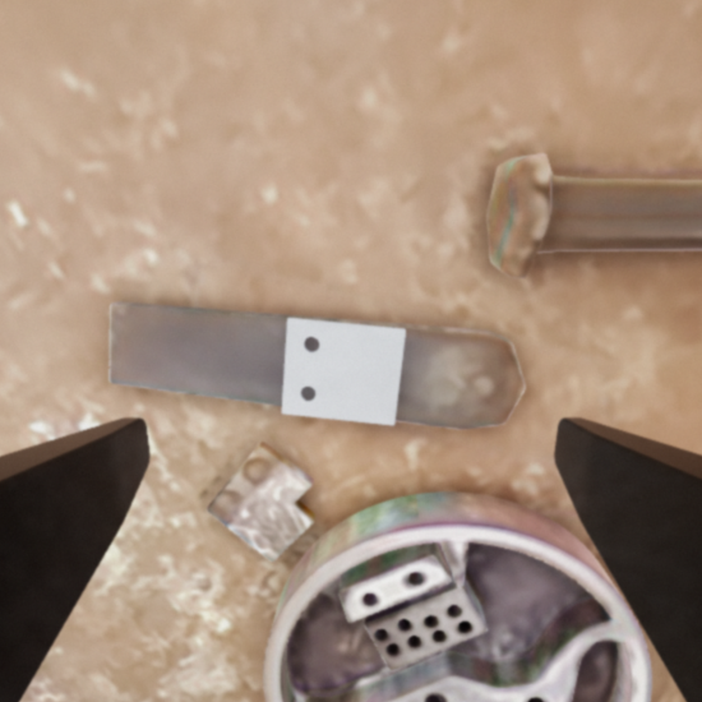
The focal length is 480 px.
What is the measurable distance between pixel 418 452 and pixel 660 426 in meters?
0.091

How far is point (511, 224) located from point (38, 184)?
0.163 metres

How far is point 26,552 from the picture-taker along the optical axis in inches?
2.67

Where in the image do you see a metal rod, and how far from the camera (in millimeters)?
[545, 211], 130 millimeters

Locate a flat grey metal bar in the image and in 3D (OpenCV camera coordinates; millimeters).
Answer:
[432,372], at (30, 8, 175)

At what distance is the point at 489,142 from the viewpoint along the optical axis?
16.1 centimetres

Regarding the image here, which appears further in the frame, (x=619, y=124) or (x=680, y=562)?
(x=619, y=124)

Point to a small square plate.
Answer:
(343, 365)

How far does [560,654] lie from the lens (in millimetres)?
179

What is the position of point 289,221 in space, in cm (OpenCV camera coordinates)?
(-2.2, -4.6, 17.0)

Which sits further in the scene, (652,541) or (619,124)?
(619,124)

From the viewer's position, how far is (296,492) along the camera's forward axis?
190mm

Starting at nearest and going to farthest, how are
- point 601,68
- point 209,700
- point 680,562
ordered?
point 680,562 → point 601,68 → point 209,700

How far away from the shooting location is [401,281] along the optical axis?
173 millimetres

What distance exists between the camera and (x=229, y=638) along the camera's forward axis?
0.701 ft

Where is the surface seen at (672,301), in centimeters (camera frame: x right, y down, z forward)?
(11.4, -1.7, 17.0)

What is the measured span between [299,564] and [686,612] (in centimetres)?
15.6

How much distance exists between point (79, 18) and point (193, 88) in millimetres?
42

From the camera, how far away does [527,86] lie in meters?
0.156

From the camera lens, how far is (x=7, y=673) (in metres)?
0.065
